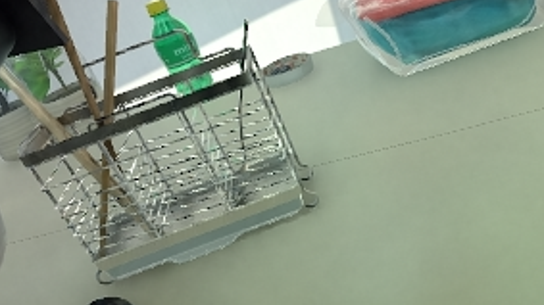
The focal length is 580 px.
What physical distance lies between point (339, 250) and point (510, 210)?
139 mm

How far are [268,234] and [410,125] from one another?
0.198 metres

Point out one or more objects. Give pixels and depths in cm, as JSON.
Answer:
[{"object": "wire basket", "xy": [125, 258], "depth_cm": 53.9}]

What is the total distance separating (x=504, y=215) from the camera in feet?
1.372

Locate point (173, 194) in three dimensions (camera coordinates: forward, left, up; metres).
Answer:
(0.600, 0.097, -0.043)

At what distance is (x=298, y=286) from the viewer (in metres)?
0.447

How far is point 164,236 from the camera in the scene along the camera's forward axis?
531mm

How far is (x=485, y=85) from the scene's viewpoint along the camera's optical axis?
618 mm

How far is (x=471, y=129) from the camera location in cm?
54.7

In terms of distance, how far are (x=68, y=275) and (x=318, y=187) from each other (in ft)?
0.880

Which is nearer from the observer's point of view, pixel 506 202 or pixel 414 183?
pixel 506 202

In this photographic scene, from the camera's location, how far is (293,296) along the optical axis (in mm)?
440

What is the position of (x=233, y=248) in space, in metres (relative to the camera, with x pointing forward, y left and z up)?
(0.533, 0.034, -0.087)

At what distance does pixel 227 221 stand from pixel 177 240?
4.8 centimetres

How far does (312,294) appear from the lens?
43.2 cm

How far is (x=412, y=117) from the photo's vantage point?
618 millimetres
